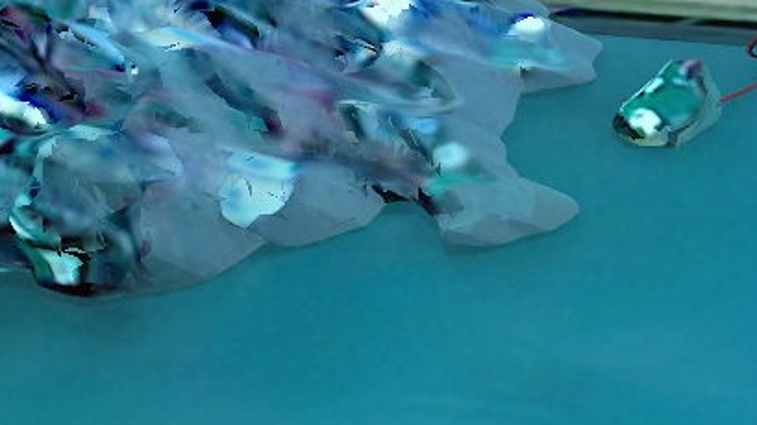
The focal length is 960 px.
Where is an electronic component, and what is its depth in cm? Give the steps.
Pixel: (670, 108)
Opposite edges: (668, 61), (716, 119)
Apparent size = sqrt((716 - 668)^2 + (119 - 61)^2) = 75 px
True size ≈ 2.7 cm
Depth = focal length * true size / apparent size = 960 * 2.7 / 75 = 34.6 cm
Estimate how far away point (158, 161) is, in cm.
26.5
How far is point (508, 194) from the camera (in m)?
0.285
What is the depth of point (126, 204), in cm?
26.5
